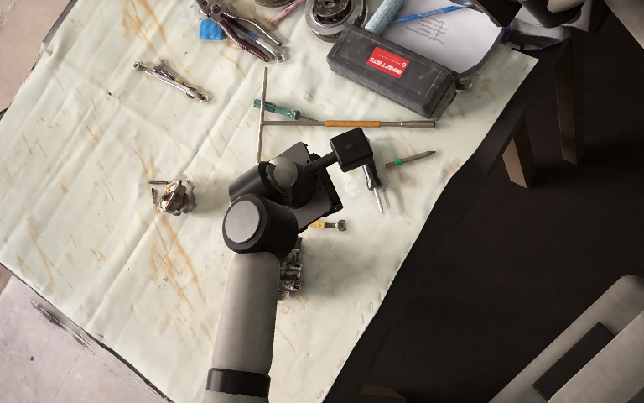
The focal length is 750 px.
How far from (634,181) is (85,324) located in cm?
133.4

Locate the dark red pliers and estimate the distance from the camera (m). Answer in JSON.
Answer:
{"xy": [212, 12], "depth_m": 1.381}

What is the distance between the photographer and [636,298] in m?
1.60

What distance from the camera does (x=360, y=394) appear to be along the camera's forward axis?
1517 millimetres

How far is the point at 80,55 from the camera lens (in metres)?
1.48

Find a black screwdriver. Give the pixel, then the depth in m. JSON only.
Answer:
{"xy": [374, 184], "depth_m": 1.183}

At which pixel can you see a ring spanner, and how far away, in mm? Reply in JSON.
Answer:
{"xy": [263, 44], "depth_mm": 1340}

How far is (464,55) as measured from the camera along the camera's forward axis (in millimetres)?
1195

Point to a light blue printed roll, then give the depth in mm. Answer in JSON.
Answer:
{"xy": [386, 17], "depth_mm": 1233}

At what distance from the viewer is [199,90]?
4.492 feet

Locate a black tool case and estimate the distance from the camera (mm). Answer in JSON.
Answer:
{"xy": [400, 71], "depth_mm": 1194}

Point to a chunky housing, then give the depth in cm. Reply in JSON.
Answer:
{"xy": [166, 205], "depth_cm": 127.6}

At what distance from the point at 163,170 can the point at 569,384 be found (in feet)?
3.02

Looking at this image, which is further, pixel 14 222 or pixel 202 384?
pixel 14 222

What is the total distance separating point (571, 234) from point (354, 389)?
0.96m

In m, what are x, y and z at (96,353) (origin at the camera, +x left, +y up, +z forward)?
(0.668, -0.452, 2.229)

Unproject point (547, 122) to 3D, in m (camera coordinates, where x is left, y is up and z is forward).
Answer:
(-0.593, 0.206, 1.970)

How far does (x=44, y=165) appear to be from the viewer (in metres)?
1.44

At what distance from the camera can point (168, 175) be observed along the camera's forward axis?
4.403 ft

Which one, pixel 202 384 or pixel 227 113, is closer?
pixel 202 384

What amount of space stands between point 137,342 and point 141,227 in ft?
0.66

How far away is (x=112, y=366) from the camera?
220.1 cm

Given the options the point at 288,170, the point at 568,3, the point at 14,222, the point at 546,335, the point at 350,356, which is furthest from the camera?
the point at 546,335
